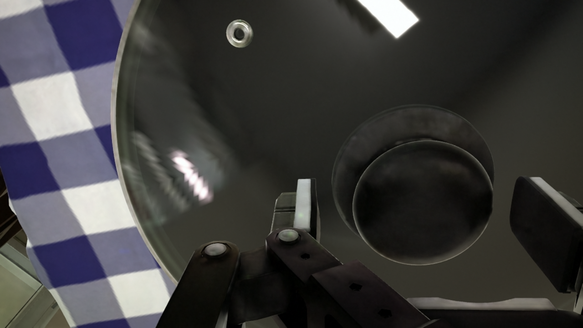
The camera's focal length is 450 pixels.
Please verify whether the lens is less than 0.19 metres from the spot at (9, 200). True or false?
false

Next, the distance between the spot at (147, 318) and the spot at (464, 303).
0.334 metres

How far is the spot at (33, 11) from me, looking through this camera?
0.280 metres

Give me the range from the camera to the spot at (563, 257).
0.127 metres

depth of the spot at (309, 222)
0.128 metres

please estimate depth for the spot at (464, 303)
0.096 metres

